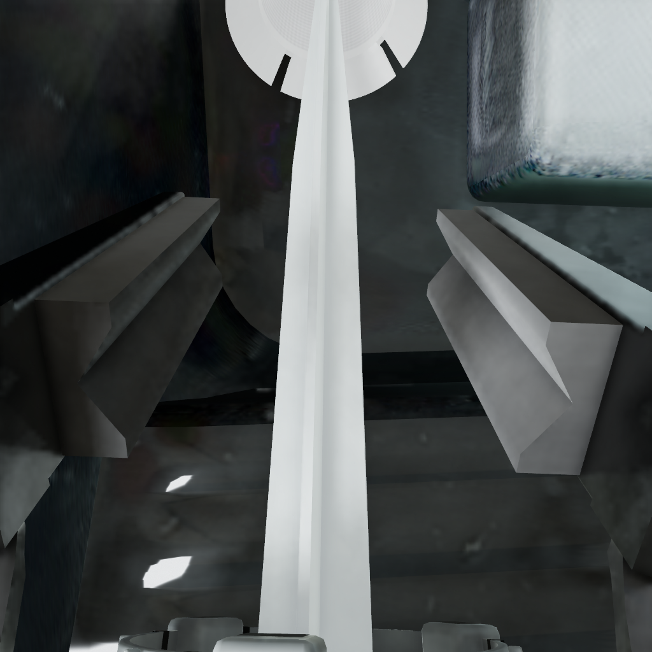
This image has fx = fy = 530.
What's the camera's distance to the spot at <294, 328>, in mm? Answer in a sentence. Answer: The z-distance from the camera to the spot at <294, 328> is 157mm.
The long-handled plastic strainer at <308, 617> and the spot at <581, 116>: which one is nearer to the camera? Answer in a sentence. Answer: Between the long-handled plastic strainer at <308, 617> and the spot at <581, 116>, the lens is nearest to the long-handled plastic strainer at <308, 617>.
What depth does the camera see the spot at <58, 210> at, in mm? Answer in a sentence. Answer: From the lens, the spot at <58, 210> is about 154mm away.
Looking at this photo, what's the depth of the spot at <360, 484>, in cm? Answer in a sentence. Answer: Measured from the camera, the spot at <360, 484> is 13.4cm away.
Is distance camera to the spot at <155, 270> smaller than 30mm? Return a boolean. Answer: false
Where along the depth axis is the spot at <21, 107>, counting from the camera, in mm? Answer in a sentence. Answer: Along the camera's viewing axis, the spot at <21, 107> is 140mm out.
